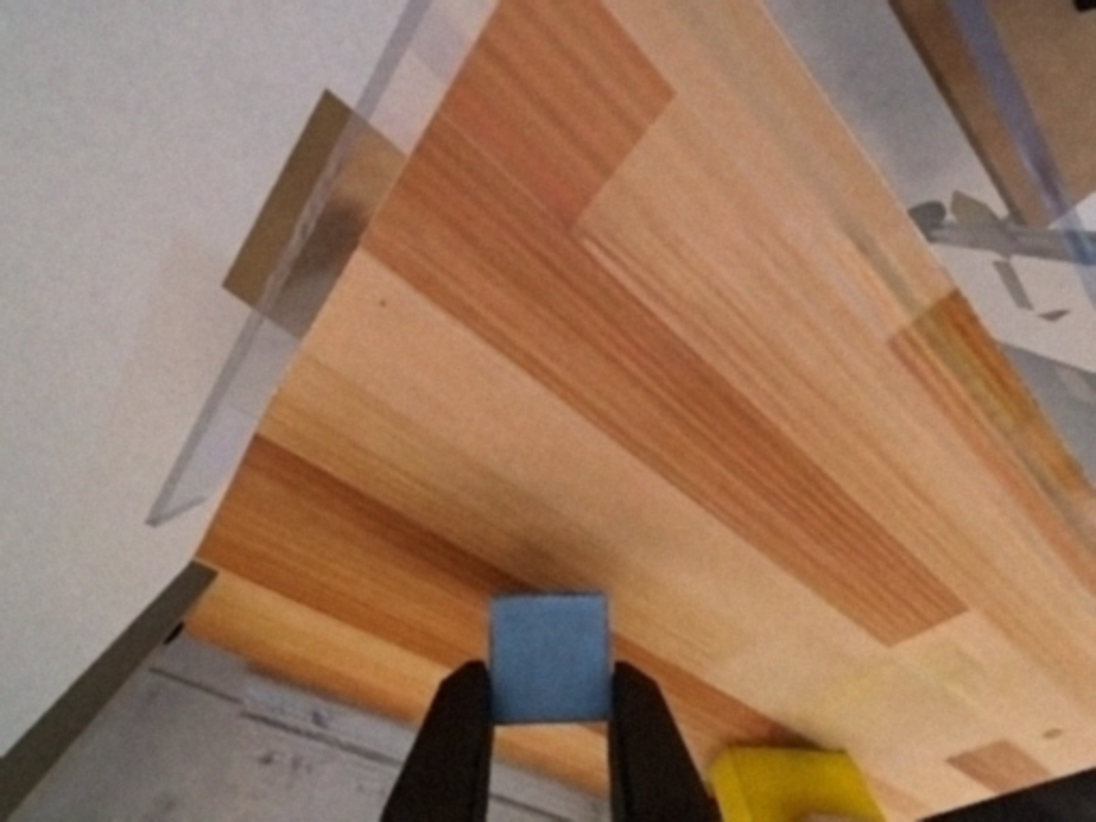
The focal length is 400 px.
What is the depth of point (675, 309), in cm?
9.1
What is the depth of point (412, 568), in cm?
13.3
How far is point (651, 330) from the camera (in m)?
0.094
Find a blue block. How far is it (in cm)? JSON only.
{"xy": [564, 634], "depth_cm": 9.8}
